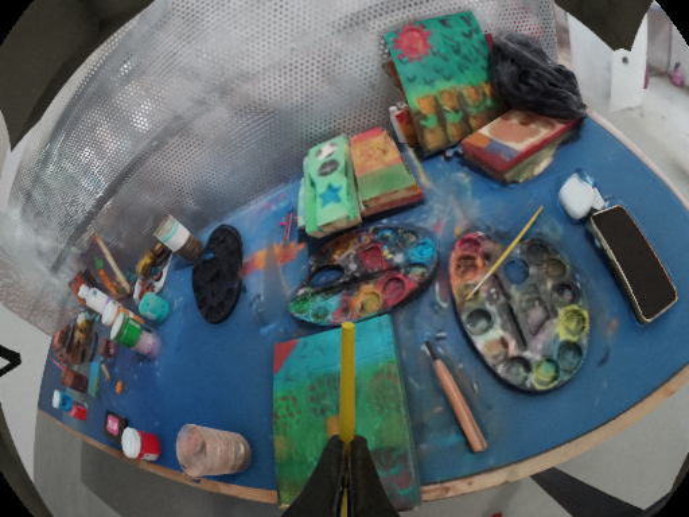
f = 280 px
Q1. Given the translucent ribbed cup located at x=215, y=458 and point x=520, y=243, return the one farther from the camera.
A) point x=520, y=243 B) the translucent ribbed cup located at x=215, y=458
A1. A)

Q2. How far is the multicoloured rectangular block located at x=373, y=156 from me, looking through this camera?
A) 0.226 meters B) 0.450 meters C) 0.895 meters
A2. B)

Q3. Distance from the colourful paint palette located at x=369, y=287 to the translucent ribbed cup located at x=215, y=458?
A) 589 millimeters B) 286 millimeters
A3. B)

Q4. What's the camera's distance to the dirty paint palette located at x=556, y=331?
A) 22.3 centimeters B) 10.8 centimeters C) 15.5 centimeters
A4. A)

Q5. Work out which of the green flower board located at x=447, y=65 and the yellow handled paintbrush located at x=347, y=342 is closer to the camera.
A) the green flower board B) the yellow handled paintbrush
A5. B)

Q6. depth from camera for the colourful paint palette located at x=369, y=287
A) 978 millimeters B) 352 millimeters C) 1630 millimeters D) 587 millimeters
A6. B)

